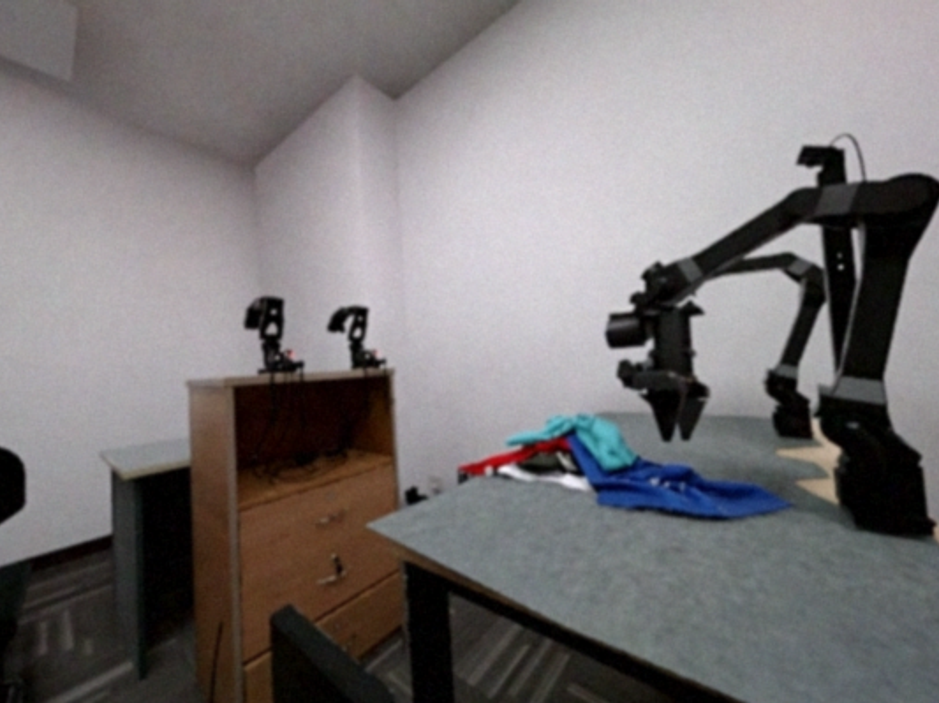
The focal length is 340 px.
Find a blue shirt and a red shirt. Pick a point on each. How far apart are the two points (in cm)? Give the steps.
Blue shirt: at (636, 488), depth ≈ 51.1 cm
Red shirt: at (545, 446), depth ≈ 65.7 cm
Offset in the image plane ≈ 11.0 cm
Depth offset = 65.7 − 51.1 = 14.6 cm
Distance = √(offset in the image plane² + depth offset²) = √(11.0² + 14.6²) = 18.3 cm
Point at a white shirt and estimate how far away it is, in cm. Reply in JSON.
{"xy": [582, 481], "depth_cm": 60.9}
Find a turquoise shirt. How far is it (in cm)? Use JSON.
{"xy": [585, 427], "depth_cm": 62.8}
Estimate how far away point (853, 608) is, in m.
0.290
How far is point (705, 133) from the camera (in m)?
1.229
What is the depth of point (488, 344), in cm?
182.4
